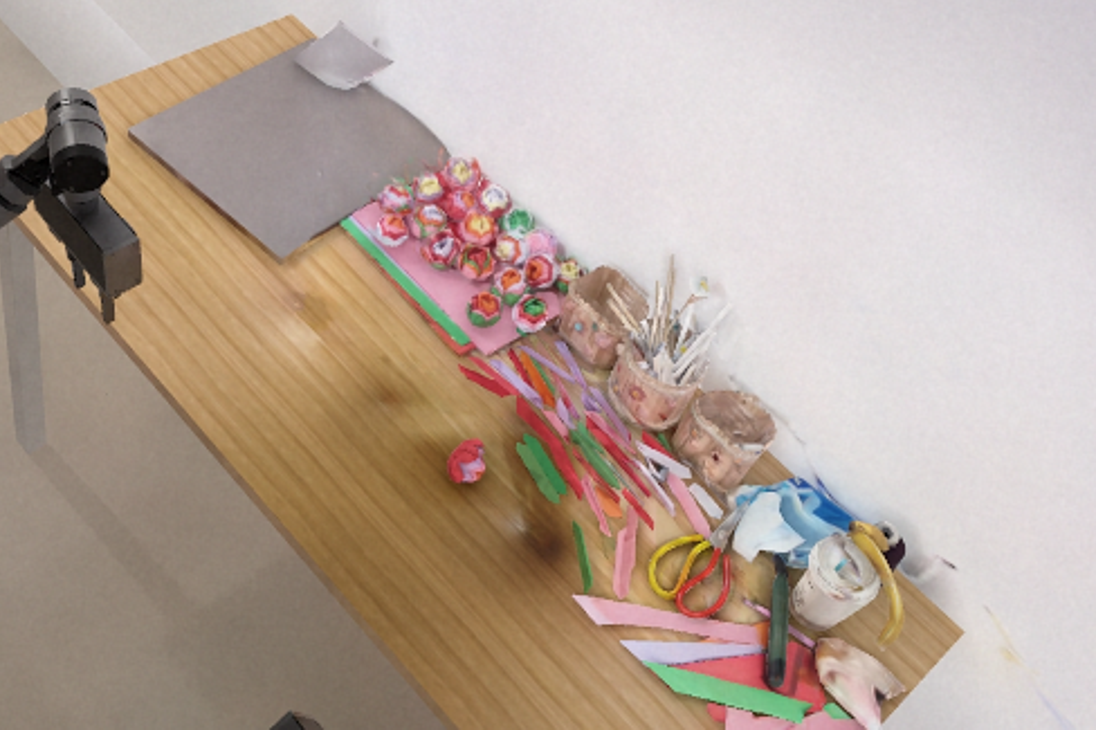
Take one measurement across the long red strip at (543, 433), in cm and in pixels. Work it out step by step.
True span ≈ 16.2 cm
Endpoints: (516, 395), (583, 490)
Apparent span = √((583 - 516)² + (490 - 395)²) = 116 px
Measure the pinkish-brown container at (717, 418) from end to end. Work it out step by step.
True span ≈ 12.1 cm
Endpoints: (693, 469), (752, 399)
Apparent span = √((752 - 693)² + (469 - 399)²) = 92 px
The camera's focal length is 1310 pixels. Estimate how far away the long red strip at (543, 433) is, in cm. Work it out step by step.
Depth = focal length · true span / apparent span = 1310 · 16.2 / 116 = 182.9 cm
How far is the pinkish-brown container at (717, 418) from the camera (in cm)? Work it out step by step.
Depth = focal length · true span / apparent span = 1310 · 12.1 / 92 = 172.3 cm
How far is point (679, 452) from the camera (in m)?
1.766
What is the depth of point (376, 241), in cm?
190.3
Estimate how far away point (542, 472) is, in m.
1.707
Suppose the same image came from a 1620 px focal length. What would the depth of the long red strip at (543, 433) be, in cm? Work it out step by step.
Depth = focal length · true span / apparent span = 1620 · 16.2 / 116 = 226.2 cm
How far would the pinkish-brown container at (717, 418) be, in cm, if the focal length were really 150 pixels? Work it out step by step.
Depth = focal length · true span / apparent span = 150 · 12.1 / 92 = 19.7 cm
